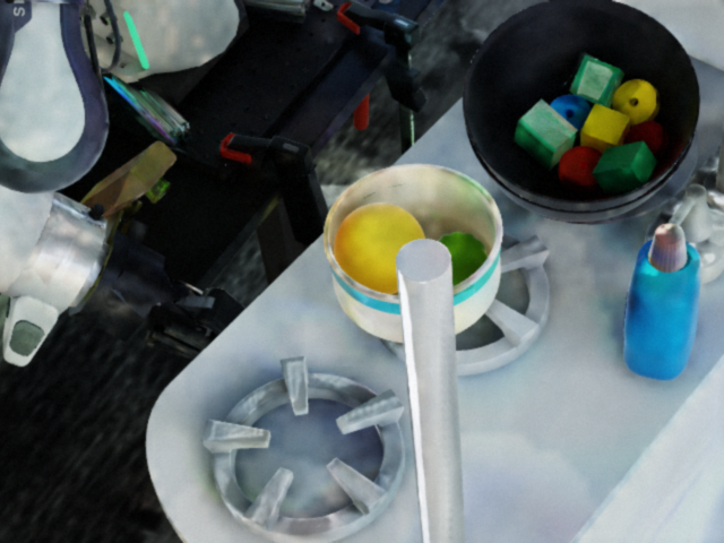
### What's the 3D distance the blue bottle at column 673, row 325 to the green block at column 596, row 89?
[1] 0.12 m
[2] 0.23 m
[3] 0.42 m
[2] 0.23 m

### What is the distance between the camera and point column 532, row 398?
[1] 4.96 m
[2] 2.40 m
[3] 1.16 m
[3] 1.16 m

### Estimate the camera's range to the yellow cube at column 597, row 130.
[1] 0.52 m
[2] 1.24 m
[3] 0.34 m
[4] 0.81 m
[2] 1.24 m

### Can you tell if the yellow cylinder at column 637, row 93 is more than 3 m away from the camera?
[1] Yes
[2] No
[2] No

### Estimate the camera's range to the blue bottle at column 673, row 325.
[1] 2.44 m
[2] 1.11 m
[2] 1.11 m

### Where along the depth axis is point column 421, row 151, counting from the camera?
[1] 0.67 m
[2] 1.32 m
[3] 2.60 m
[2] 1.32 m

